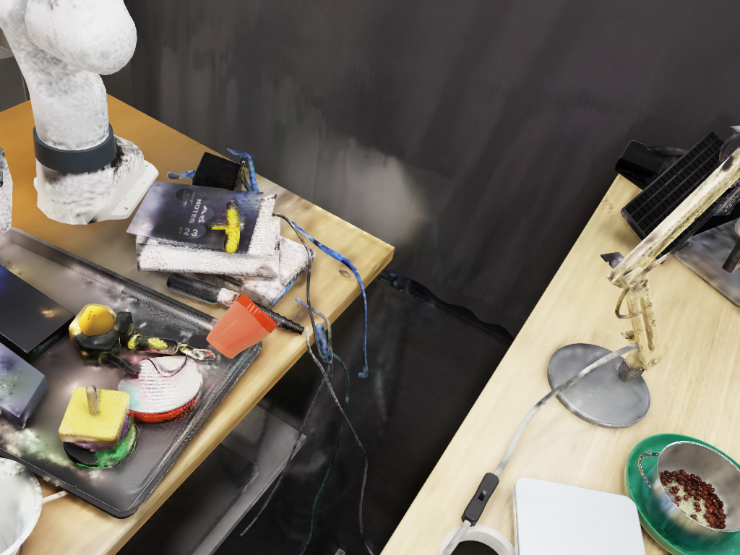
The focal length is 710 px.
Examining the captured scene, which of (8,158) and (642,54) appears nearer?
(8,158)

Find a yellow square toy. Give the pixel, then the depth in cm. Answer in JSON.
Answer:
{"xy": [100, 415], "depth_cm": 87.3}

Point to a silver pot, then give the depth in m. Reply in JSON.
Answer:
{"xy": [688, 530], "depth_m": 0.820}

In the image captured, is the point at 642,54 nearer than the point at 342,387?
Yes

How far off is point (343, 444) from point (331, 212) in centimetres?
80.2

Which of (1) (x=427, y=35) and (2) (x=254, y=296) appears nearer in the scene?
(2) (x=254, y=296)

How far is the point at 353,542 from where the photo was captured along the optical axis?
1616mm

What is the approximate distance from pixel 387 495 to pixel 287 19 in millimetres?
1292

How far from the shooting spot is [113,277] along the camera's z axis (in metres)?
1.09

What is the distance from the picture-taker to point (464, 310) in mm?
2200

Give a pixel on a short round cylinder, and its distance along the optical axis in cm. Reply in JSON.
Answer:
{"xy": [177, 381], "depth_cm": 95.4}

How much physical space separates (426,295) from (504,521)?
1.41 metres

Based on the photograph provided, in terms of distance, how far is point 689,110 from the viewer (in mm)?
1561

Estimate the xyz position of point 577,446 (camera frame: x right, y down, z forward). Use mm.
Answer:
(271, 221, 931)

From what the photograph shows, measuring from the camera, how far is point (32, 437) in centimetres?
89.4

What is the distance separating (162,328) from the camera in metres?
1.06

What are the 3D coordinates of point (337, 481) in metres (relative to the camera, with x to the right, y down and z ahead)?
(-0.080, 0.495, 1.723)

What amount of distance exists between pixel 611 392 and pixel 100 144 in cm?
87.1

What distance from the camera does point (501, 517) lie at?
0.83 metres

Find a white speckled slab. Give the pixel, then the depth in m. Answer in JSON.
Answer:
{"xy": [264, 230], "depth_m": 1.177}

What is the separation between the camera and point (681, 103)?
61.58 inches

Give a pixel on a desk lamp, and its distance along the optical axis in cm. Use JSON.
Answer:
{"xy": [616, 399], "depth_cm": 99.0}
